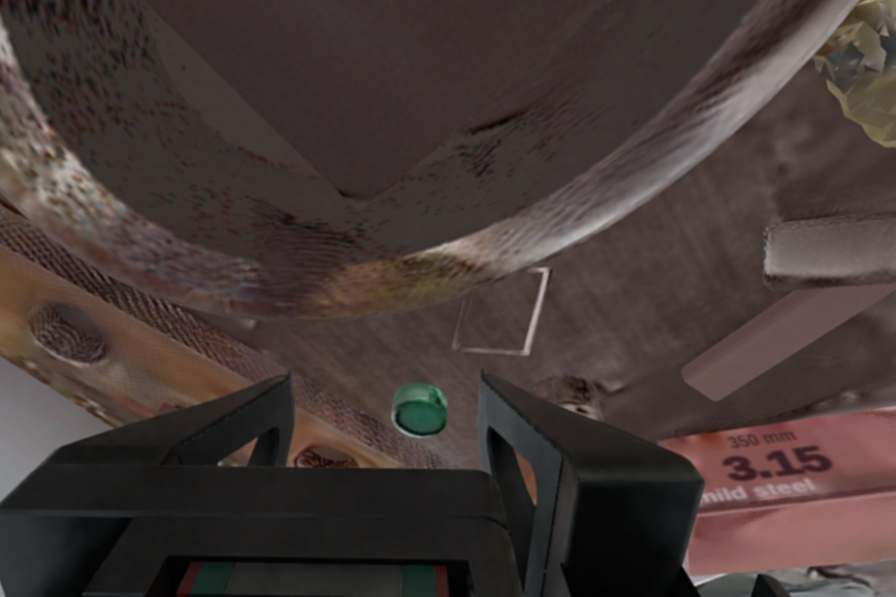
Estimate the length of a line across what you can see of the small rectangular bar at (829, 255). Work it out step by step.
Actual size ≈ 2.6 cm
Edge pixels: (827, 218), (832, 287)
Size in the image = √((832 − 827)² + (287 − 218)²) = 69 px
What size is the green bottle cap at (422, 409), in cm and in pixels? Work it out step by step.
Actual size ≈ 2.7 cm
Edge pixels: (392, 408), (446, 411)
Size in the image = √((446 − 392)² + (411 − 408)²) = 54 px
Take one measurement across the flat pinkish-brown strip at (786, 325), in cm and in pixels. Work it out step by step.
Actual size ≈ 2.3 cm
Edge pixels: (773, 304), (800, 348)
Size in the image = √((800 − 773)² + (348 − 304)²) = 52 px
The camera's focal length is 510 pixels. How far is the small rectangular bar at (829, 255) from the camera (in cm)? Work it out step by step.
Distance from the camera = focal length × actual size / size in the image = 510 × 2.6 / 69 = 19.2 cm
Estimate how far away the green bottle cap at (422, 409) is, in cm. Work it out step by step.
Distance from the camera = focal length × actual size / size in the image = 510 × 2.7 / 54 = 25.5 cm
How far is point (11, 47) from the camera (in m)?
0.122
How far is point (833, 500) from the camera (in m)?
0.221
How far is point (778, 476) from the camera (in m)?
0.231
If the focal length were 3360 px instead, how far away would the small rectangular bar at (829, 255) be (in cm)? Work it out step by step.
Distance from the camera = focal length × actual size / size in the image = 3360 × 2.6 / 69 = 126.6 cm
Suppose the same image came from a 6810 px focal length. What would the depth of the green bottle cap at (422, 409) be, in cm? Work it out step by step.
Distance from the camera = focal length × actual size / size in the image = 6810 × 2.7 / 54 = 340.5 cm
